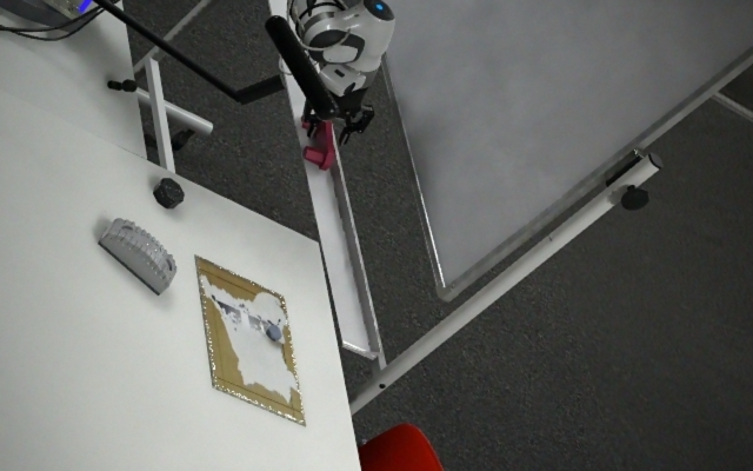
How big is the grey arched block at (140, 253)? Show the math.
Real span ~ 14.1 cm
Edges: (108, 225), (171, 280)
Span in pixels = sqrt((171 - 108)**2 + (280 - 225)**2) = 84 px
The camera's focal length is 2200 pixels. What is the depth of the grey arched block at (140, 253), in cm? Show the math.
Depth = focal length * real span / span in pixels = 2200 * 14.1 / 84 = 369.3 cm
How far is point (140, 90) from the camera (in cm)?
528.9
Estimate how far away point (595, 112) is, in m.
3.972
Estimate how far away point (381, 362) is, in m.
4.186
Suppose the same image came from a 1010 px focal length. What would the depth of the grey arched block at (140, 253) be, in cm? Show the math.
Depth = focal length * real span / span in pixels = 1010 * 14.1 / 84 = 169.5 cm
